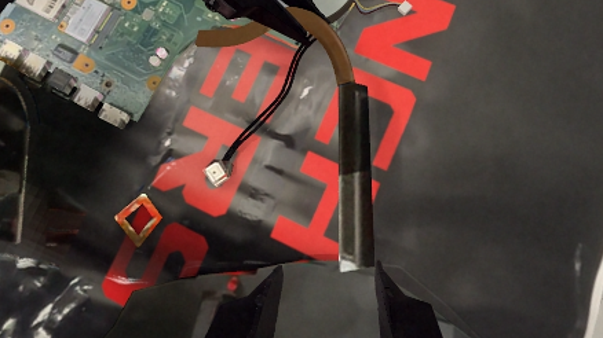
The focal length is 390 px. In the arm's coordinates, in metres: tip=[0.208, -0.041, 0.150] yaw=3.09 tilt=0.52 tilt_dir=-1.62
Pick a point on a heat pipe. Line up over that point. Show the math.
Heat pipe: pixel (351, 204)
Spot straight below the gripper: (333, 267)
Gap right in the image ≈ 0.009 m
Gap up in the image ≈ 0.026 m
Image right, in the arm's axes = (cos(yaw), sin(yaw)) = (cos(3.09), sin(3.09)) = (-0.999, 0.052)
Image up, in the arm's axes = (-sin(yaw), cos(yaw)) = (-0.052, -0.999)
Move = gap right × image right + gap up × image up = 0.009 × (-0.999, 0.052) + 0.026 × (-0.052, -0.999) = (-0.010, -0.026) m
New position = tip + move = (0.208, -0.041) + (-0.010, -0.026) = (0.198, -0.067) m
Distance to move = √((-0.010)² + (-0.026)²) = 0.028 m
Lined up before moving (within 0.02 m)? 0.028 ≥ 0.02, so no
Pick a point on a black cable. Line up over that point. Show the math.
Black cable: pixel (212, 169)
Spot straight below the gripper: (333, 267)
Gap right in the image ≈ -0.074 m
Gap up in the image ≈ 0.058 m
Image right, in the arm's axes = (cos(yaw), sin(yaw)) = (cos(3.09), sin(3.09)) = (-0.999, 0.052)
Image up, in the arm's axes = (-sin(yaw), cos(yaw)) = (-0.052, -0.999)
Move = gap right × image right + gap up × image up = -0.074 × (-0.999, 0.052) + 0.058 × (-0.052, -0.999) = (0.071, -0.062) m
New position = tip + move = (0.208, -0.041) + (0.071, -0.062) = (0.279, -0.103) m
Distance to move = √(0.071² + (-0.062)²) = 0.094 m
Lined up before moving (within 0.02 m)? 0.094 ≥ 0.02, so no
